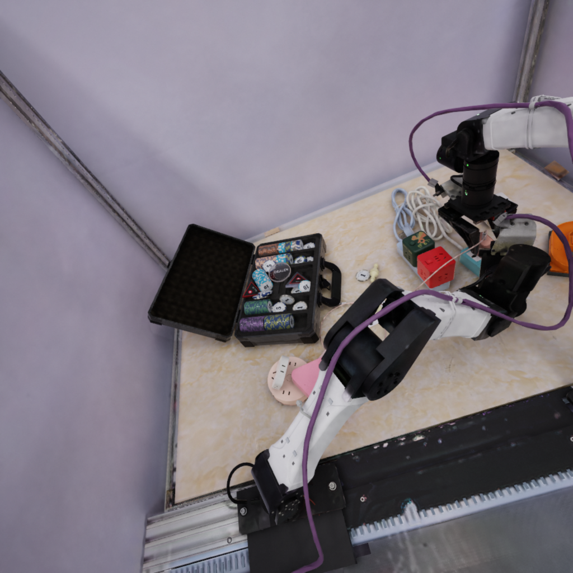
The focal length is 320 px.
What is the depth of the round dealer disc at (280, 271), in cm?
90.2
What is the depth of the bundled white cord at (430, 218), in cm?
90.9
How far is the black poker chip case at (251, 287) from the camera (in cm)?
84.1
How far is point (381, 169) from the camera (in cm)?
103.0
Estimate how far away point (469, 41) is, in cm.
81.2
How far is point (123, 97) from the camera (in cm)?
75.6
